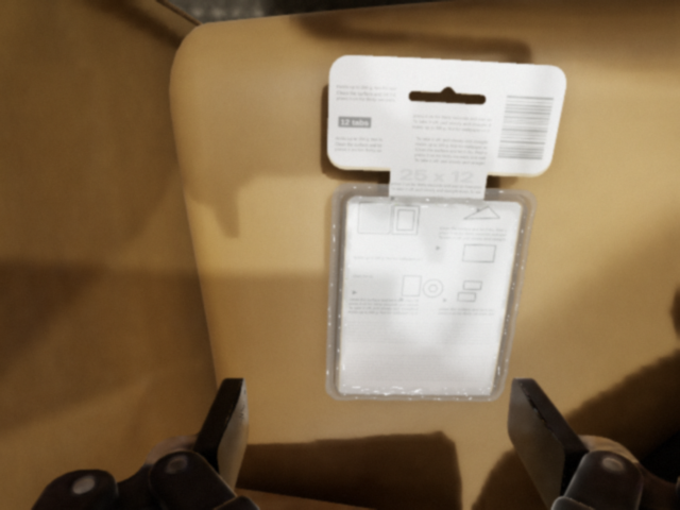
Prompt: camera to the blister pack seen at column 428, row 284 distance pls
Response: 0.220m

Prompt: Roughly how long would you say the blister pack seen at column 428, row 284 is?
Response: 0.167m

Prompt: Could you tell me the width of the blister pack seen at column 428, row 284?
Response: 0.094m

